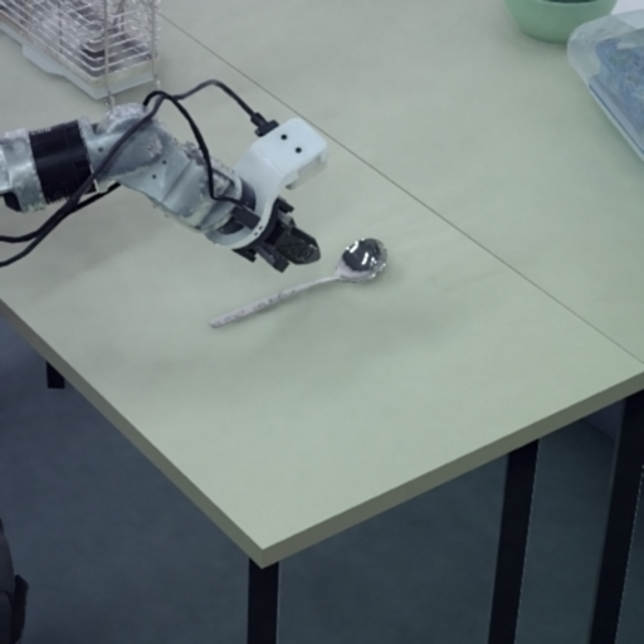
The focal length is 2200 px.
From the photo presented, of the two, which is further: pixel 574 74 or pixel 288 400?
pixel 574 74

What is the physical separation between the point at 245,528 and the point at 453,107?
661 millimetres

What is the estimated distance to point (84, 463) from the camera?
292.0 centimetres

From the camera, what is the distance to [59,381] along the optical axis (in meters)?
3.04

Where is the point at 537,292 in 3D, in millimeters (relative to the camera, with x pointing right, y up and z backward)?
(188, 26, -1922)

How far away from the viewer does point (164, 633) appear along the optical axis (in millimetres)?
2667

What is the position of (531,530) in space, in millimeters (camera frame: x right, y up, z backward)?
(270, -269, -2845)

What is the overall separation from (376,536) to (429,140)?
0.83 meters

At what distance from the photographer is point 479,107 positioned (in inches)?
85.69

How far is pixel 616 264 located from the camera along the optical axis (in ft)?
6.44

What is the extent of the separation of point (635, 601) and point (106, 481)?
2.311ft

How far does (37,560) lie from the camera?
2764 mm

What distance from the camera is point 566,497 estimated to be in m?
2.90

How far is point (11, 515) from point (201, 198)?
1.20m

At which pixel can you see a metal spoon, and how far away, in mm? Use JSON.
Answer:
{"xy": [364, 264], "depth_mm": 1937}

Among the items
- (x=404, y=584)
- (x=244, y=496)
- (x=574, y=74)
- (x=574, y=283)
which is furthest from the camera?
(x=404, y=584)

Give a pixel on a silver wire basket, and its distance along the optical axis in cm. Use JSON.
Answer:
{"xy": [102, 77], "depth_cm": 213.0}

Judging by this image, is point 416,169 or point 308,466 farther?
point 416,169

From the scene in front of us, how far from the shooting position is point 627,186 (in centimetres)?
206.8
